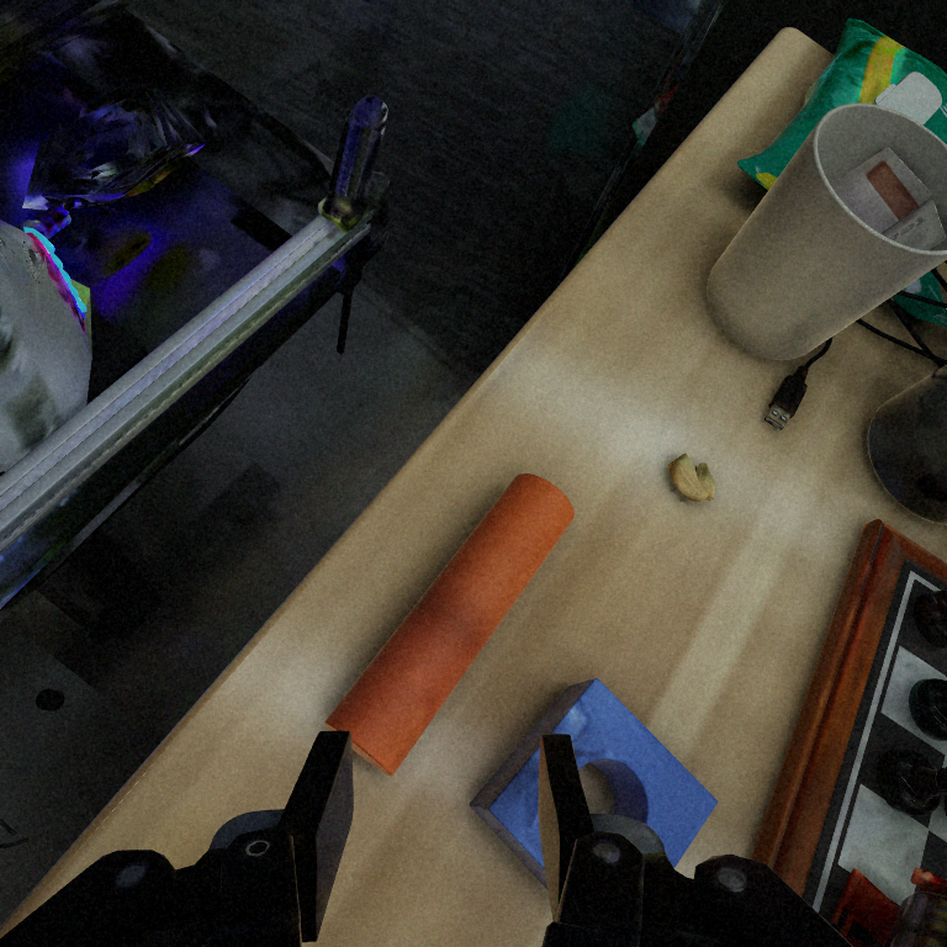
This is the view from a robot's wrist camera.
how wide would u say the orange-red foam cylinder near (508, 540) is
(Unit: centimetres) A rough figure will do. 4
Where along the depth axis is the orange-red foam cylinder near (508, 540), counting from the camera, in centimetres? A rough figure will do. 34
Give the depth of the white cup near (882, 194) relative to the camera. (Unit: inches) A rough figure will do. 17
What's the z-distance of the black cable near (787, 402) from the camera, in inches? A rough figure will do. 18
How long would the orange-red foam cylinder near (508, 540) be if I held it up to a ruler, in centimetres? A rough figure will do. 15
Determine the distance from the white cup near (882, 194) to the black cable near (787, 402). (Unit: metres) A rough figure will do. 0.13
